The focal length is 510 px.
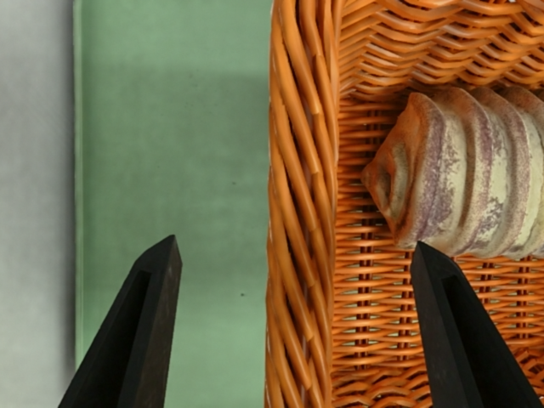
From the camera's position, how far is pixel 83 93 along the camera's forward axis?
253mm

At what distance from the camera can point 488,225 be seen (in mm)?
185

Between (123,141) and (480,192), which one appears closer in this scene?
(480,192)

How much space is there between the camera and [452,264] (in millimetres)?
100

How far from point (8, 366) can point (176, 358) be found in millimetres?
83

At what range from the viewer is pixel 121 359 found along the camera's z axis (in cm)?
9.4

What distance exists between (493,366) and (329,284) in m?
0.04

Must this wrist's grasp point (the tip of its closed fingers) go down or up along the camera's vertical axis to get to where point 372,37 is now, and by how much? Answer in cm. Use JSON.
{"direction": "up", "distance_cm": 6.6}

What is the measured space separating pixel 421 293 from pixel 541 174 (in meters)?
0.11

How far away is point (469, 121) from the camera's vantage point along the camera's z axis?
180mm

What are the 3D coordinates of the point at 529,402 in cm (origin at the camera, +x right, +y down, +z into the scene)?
(3.9, 3.0, 7.6)

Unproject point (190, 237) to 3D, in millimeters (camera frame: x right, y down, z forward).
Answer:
(-44, 18, 281)

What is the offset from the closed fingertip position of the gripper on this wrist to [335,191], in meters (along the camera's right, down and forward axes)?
(0.009, -0.013, 0.009)

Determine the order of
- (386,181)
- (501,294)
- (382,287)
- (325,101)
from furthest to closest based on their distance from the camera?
(501,294) > (382,287) > (386,181) > (325,101)

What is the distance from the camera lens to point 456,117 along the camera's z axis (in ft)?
0.60

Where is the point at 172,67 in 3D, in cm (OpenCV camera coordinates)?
(-5.2, -7.2, 27.0)

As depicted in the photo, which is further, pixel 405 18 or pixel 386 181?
pixel 386 181

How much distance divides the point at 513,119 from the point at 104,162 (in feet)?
0.63

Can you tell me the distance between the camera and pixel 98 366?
85mm

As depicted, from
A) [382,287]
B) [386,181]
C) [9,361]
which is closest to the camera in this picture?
[386,181]

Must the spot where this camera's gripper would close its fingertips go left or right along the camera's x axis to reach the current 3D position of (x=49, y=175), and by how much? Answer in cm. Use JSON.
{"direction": "left", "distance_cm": 11.7}

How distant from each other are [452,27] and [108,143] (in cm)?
17.4

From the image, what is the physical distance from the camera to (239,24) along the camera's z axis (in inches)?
11.00

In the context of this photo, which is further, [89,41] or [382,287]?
[89,41]

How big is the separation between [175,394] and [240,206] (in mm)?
111

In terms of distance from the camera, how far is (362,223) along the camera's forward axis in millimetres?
212

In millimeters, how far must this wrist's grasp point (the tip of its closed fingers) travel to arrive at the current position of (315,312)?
19
